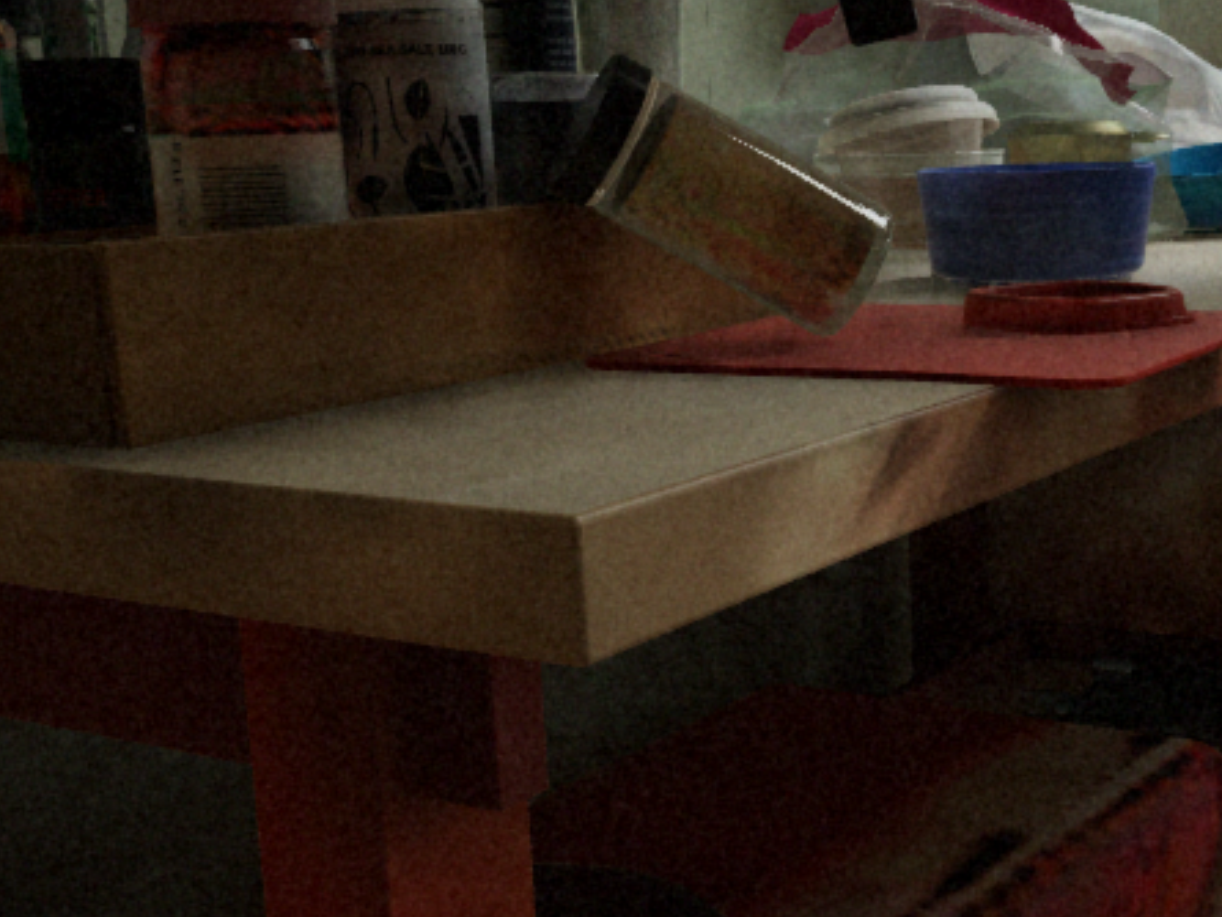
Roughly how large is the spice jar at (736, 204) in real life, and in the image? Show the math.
Real span ≈ 9.0 cm
Edge pixels: (625, 142), (873, 282)
Span in the image = √((873 - 625)² + (282 - 142)²) = 285 px
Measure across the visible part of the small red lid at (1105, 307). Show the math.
Real span ≈ 7.5 cm
Edge pixels: (964, 307), (1185, 307)
Span in the image = 1185 - 964 = 221 px
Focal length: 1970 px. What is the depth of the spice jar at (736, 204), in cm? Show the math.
Depth = focal length × real span / span in the image = 1970 × 9.0 / 285 = 62.2 cm
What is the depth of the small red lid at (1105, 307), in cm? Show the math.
Depth = focal length × real span / span in the image = 1970 × 7.5 / 221 = 66.9 cm
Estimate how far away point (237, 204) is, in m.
0.547
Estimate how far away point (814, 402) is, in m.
0.542
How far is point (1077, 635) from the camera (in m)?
1.480
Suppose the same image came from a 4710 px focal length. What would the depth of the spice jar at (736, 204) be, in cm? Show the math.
Depth = focal length × real span / span in the image = 4710 × 9.0 / 285 = 148.7 cm
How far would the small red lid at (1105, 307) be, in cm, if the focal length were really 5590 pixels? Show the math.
Depth = focal length × real span / span in the image = 5590 × 7.5 / 221 = 189.7 cm
